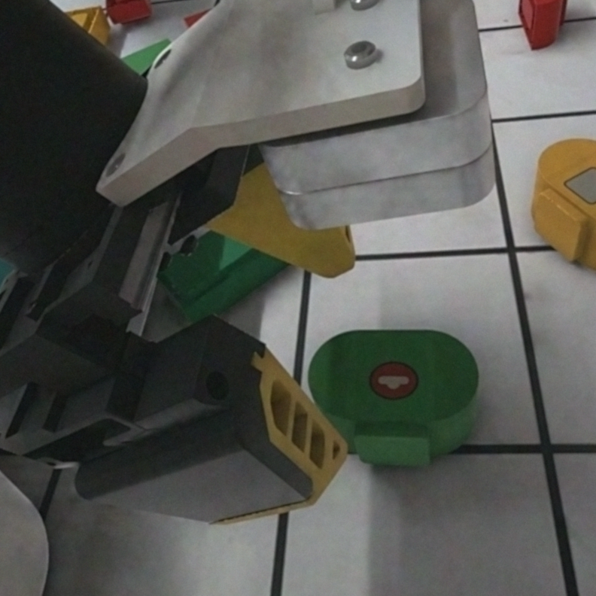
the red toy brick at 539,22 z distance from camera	37cm
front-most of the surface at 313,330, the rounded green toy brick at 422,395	the rounded green toy brick at 422,395
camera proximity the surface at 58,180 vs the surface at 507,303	the surface at 58,180
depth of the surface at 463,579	21cm
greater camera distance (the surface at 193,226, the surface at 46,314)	the surface at 193,226
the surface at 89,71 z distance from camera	13cm
